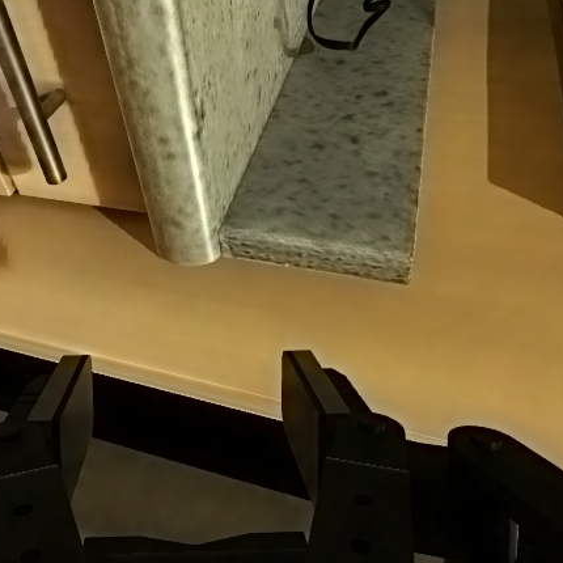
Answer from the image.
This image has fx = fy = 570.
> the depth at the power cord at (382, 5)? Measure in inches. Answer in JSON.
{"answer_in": 11.8}
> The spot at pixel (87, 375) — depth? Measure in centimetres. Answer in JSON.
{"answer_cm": 14.0}
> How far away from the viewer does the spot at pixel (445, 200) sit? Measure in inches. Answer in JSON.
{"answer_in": 13.9}
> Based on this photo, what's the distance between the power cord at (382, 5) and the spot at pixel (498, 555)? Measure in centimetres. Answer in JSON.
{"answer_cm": 27.2}
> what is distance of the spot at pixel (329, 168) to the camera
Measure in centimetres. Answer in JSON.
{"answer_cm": 34.2}
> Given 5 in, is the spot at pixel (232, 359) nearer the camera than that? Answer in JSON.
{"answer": false}
